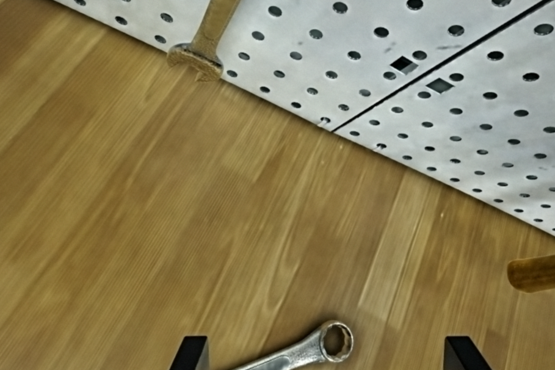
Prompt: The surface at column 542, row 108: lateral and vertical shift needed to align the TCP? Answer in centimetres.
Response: 13.0 cm right; 7.6 cm up

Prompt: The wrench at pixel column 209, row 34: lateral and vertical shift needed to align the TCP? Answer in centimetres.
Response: 4.9 cm left; 11.1 cm up

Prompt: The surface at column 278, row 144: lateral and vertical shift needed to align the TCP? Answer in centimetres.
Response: 2.2 cm left; 4.6 cm up

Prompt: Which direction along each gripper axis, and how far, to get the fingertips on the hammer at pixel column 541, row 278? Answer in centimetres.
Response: 15.2 cm right; 3.7 cm down; 13.2 cm forward

